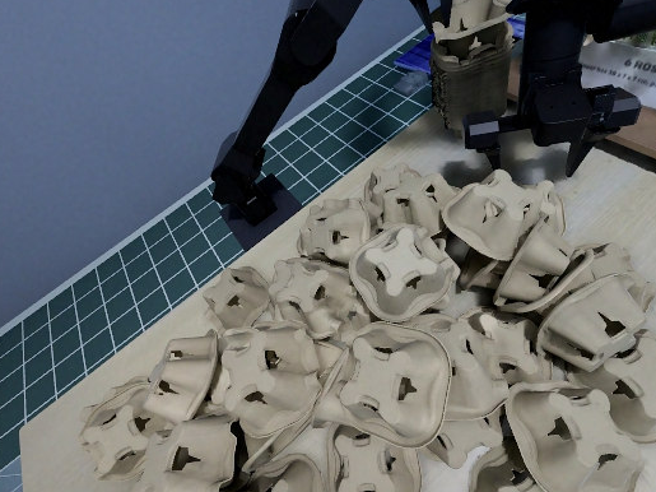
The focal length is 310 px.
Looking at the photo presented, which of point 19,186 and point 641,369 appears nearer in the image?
point 641,369

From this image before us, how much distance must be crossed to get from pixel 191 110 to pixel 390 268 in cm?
108.8

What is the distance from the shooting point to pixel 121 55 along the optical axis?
0.96 meters

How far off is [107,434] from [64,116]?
37.57 inches

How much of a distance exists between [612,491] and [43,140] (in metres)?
1.40

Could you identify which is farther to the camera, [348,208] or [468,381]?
[348,208]

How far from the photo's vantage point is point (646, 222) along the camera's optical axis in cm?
37.6

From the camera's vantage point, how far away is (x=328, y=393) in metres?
0.32

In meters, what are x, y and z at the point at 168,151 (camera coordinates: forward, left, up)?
(1.178, 0.553, 0.333)

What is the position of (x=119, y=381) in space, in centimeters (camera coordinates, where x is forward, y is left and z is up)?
(53.9, 33.8, -22.7)

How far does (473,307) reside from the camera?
40.0 centimetres

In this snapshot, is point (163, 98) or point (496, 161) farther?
point (163, 98)

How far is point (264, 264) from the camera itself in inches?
22.18

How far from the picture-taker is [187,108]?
1128mm

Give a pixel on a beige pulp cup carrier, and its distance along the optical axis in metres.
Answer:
[511, 236], 0.307 metres

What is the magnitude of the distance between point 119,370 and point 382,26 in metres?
1.48

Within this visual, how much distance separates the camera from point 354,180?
59.5 centimetres

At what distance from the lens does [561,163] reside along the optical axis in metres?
0.46
